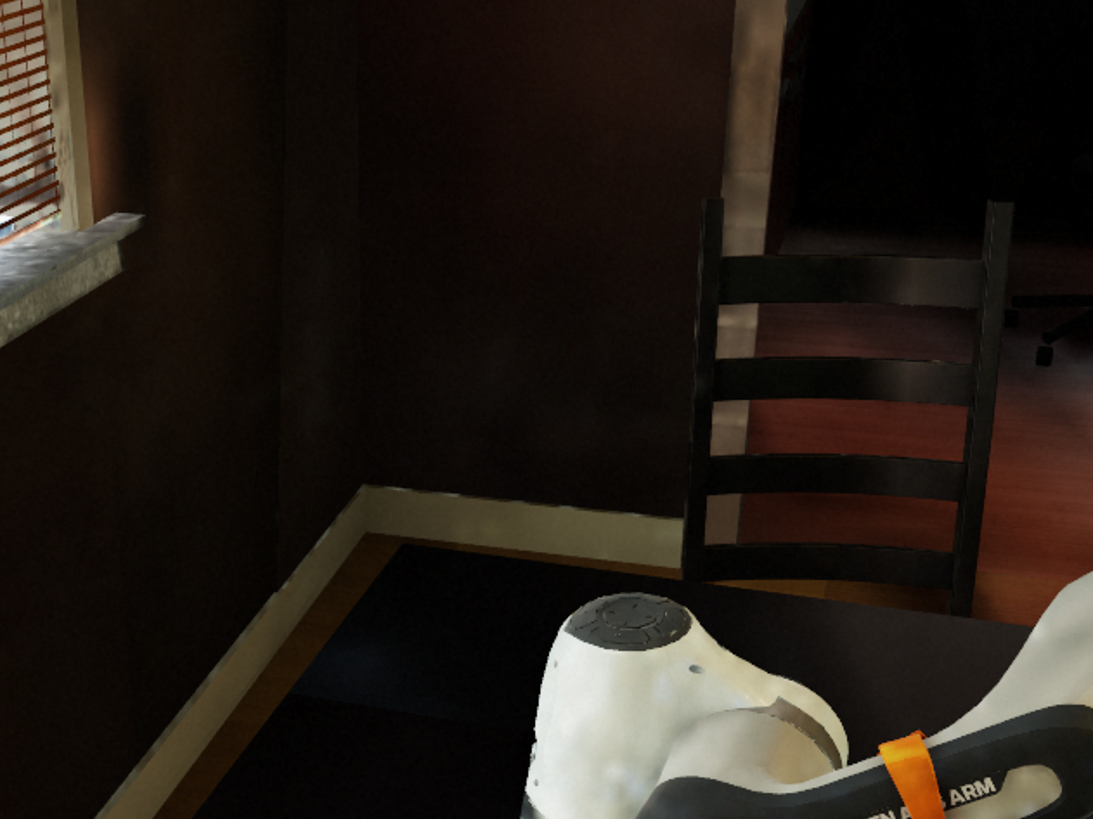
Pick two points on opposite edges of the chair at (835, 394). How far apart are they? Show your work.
Physical span ≈ 39.0 cm
Edge pixels: (692, 380), (994, 410)
Span in the image = √((994 - 692)² + (410 - 380)²) = 303 px
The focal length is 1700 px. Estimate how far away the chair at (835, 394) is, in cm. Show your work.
Depth = focal length · physical span / span in the image = 1700 · 39.0 / 303 = 218.8 cm
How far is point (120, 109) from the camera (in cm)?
240.4
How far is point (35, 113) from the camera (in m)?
2.26
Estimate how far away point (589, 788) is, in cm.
98.4
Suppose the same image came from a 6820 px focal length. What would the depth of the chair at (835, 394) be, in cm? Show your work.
Depth = focal length · physical span / span in the image = 6820 · 39.0 / 303 = 877.8 cm
